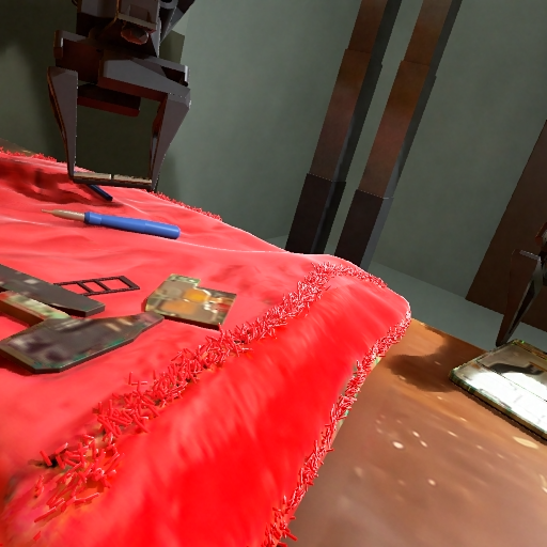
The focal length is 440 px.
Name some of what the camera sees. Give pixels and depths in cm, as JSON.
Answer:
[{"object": "dark angular slab", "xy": [43, 349], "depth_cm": 14.7}, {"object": "blue screwdriver", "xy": [143, 225], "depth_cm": 33.2}, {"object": "circuit board", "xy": [189, 303], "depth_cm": 21.9}]

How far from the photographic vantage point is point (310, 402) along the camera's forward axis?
0.597ft

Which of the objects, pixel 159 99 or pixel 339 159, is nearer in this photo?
pixel 159 99

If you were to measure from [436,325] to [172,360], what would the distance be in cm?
204.5

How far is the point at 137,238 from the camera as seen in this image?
0.32 metres

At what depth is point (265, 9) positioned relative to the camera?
5.894 ft

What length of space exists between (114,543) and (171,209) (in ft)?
1.20

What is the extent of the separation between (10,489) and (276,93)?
220.5 centimetres

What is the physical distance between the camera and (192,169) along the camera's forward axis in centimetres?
179.9

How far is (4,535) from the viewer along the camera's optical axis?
9.9cm

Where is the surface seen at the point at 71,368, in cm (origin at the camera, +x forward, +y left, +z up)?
(14.7, 6.8, -3.2)

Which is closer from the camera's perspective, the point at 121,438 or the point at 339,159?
the point at 121,438

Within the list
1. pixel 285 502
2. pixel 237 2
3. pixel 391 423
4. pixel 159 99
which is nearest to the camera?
pixel 285 502

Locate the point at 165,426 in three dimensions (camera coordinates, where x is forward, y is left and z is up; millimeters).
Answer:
(127, 32, -45)

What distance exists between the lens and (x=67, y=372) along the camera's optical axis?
145 millimetres

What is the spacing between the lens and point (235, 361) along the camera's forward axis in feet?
0.55

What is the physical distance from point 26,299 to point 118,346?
1.86 inches

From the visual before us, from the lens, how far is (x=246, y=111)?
6.426 feet
